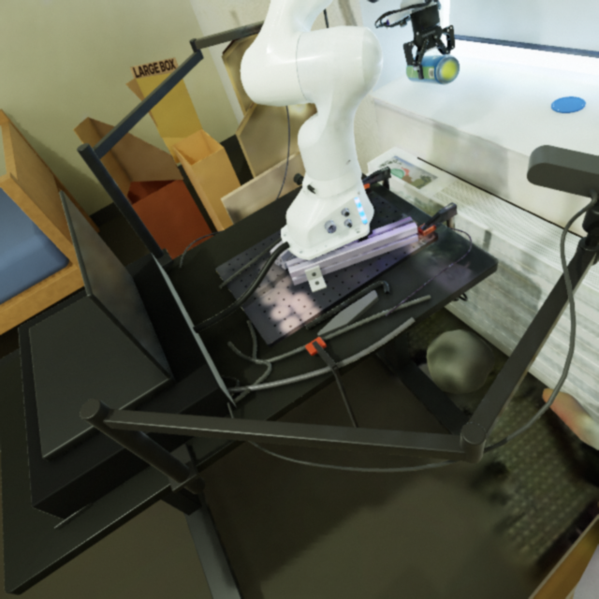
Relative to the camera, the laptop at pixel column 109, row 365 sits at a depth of 0.82 meters.
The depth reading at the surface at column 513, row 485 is 1.26 meters.
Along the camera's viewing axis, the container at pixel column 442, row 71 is 1.15 meters out.
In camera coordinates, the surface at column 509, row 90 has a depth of 1.20 meters.
